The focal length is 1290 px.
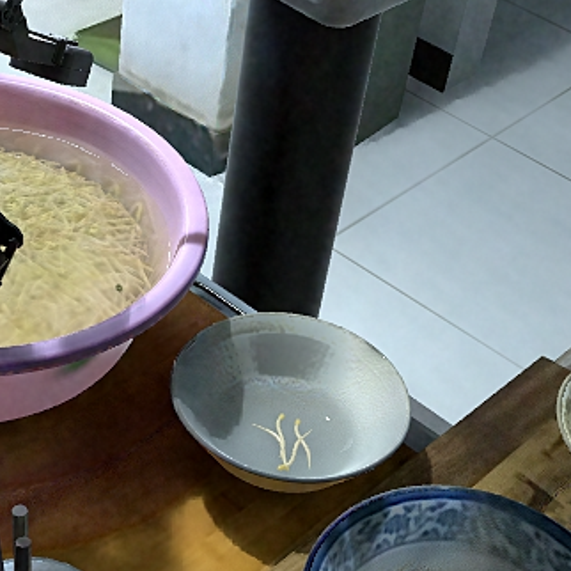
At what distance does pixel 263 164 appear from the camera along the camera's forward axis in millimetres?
1310

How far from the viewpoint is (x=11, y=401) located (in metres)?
0.88

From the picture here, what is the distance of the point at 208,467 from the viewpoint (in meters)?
0.92

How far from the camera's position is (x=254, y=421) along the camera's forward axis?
0.95 m

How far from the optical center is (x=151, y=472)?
2.973ft

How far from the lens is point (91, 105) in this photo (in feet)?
3.42

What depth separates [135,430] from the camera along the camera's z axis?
93.5cm
